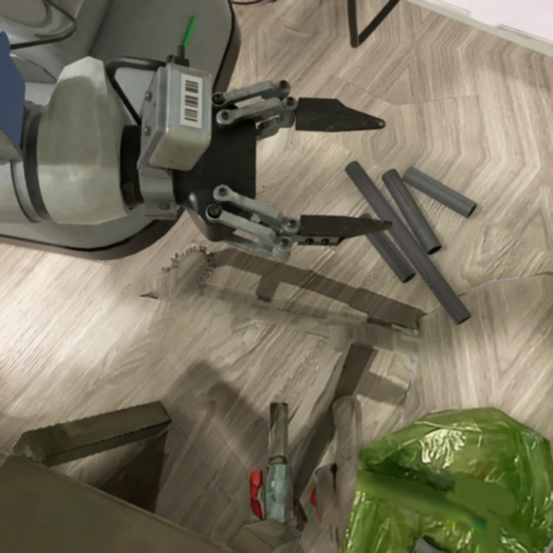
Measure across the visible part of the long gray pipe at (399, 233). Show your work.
Real size ≈ 32.1 cm
Edges: (348, 164), (465, 321)
Size in the image = √((465 − 348)² + (321 − 164)²) = 196 px
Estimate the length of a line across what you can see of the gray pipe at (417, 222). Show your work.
Real size ≈ 15.6 cm
Edges: (386, 171), (435, 252)
Size in the image = √((435 − 386)² + (252 − 171)²) = 95 px
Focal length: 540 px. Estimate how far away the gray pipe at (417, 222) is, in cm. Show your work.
Depth = focal length × real size ÷ size in the image = 540 × 15.6 ÷ 95 = 88.7 cm
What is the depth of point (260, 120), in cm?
38.0
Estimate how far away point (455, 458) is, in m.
0.753
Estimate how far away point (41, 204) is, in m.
0.328
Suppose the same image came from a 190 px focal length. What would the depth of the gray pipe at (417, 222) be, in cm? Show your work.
Depth = focal length × real size ÷ size in the image = 190 × 15.6 ÷ 95 = 31.2 cm
